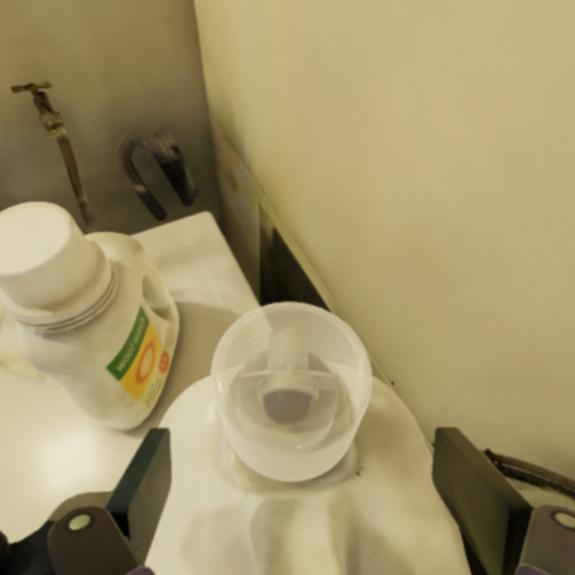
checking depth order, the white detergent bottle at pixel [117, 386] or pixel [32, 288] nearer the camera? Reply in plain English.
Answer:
Depth-wise, of the white detergent bottle at pixel [117, 386] and pixel [32, 288], the nearer is pixel [32, 288].
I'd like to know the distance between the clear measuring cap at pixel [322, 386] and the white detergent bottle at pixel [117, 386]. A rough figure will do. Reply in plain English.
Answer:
The real-world distance between the clear measuring cap at pixel [322, 386] and the white detergent bottle at pixel [117, 386] is approximately 23 centimeters.
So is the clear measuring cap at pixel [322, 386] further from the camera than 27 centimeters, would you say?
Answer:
no
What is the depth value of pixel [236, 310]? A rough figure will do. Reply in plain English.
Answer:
Pixel [236, 310] lies at roughly 46 centimeters from the camera.
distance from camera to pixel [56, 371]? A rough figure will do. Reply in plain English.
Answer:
Measured from the camera, pixel [56, 371] is 26 centimeters away.
